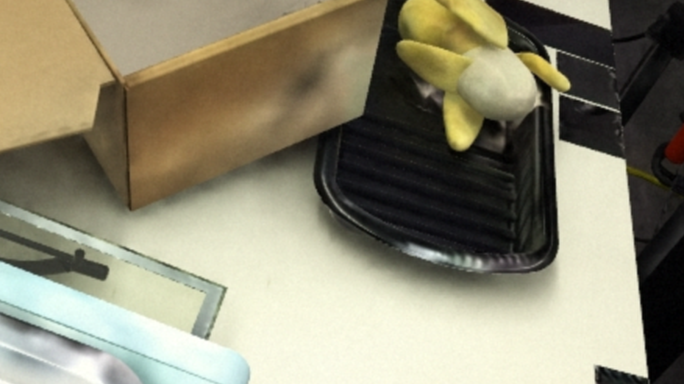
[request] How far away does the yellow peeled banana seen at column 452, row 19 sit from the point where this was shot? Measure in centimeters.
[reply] 76.6 centimetres.
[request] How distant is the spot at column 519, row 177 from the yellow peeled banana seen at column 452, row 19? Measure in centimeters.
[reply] 11.5 centimetres.
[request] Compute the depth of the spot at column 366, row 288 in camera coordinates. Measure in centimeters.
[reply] 65.5 centimetres.
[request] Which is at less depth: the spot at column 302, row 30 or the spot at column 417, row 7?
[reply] The spot at column 302, row 30.
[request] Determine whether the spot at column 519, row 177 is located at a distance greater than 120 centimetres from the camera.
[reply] No.
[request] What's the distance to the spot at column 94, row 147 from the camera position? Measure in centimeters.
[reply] 64.4 centimetres.
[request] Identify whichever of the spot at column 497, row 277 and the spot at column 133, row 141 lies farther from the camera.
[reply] The spot at column 497, row 277.
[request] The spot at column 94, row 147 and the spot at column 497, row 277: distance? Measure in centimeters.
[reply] 25.4 centimetres.
